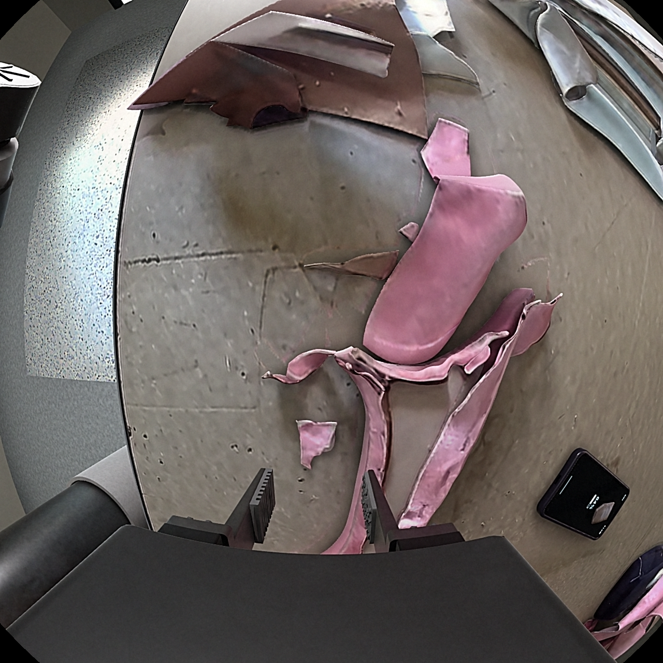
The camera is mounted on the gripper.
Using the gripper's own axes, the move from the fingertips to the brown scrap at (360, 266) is 3.0 centimeters to the right, 13.5 centimeters up and 6.8 centimeters forward.
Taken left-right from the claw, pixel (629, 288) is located 34.4 centimeters to the right.
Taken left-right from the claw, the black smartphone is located 29.1 centimeters to the right.
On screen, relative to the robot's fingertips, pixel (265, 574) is lower.
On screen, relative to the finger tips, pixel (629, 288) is higher.
